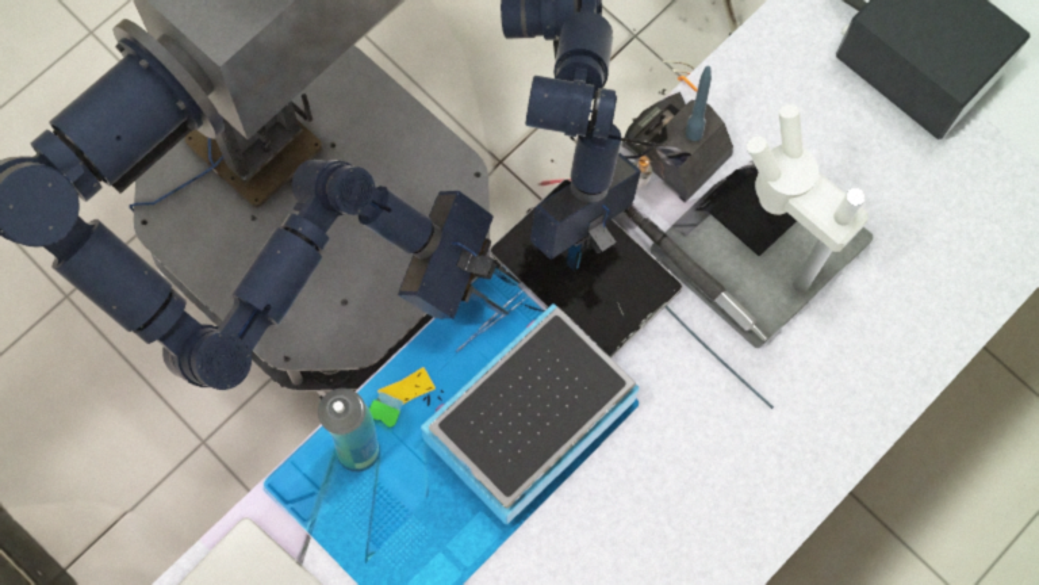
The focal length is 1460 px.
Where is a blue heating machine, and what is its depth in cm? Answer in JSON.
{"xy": [567, 381], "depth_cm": 198.3}
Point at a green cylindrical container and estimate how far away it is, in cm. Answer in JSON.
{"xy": [359, 439], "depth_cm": 190.5}
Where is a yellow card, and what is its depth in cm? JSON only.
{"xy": [411, 389], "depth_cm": 209.1}
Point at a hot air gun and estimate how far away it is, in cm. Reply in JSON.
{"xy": [740, 316], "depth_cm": 209.4}
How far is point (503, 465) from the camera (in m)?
1.95
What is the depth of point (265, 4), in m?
1.69
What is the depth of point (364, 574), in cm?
201.0
